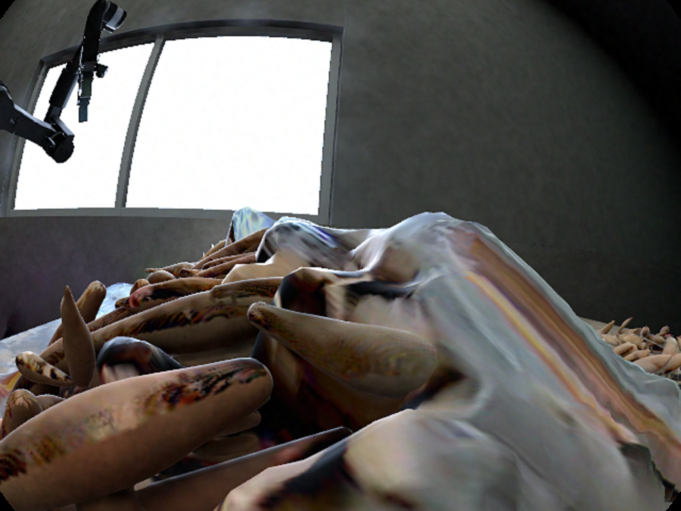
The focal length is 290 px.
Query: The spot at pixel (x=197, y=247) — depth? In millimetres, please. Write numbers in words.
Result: Nine hundred seventeen millimetres.
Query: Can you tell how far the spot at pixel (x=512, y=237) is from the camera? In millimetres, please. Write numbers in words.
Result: One thousand one hundred seventy millimetres.
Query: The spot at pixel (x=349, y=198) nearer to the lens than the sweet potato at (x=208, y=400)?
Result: No.
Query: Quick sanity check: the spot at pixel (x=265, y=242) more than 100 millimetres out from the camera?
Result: Yes.
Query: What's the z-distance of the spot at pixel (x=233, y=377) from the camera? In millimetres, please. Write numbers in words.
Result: Seventy-four millimetres.
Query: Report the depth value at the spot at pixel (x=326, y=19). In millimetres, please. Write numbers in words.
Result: Nine hundred sixty-six millimetres.
